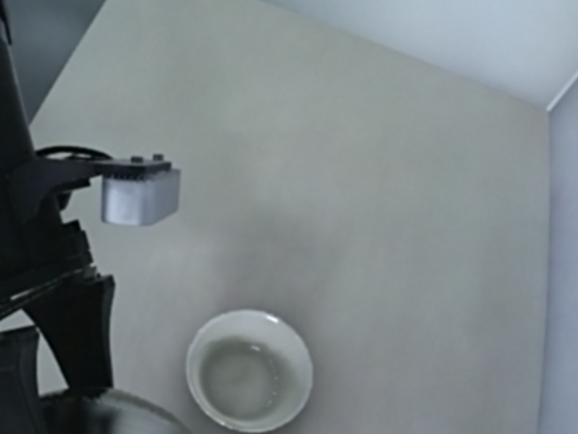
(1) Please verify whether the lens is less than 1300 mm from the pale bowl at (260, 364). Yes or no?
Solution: Yes
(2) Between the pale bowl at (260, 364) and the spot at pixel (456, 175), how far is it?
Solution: Approx. 394 mm
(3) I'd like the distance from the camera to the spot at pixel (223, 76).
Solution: Approx. 922 mm
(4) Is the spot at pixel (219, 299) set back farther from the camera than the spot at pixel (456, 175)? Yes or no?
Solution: No
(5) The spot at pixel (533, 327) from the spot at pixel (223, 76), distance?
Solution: Approx. 527 mm
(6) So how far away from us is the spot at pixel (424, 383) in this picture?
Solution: Approx. 781 mm
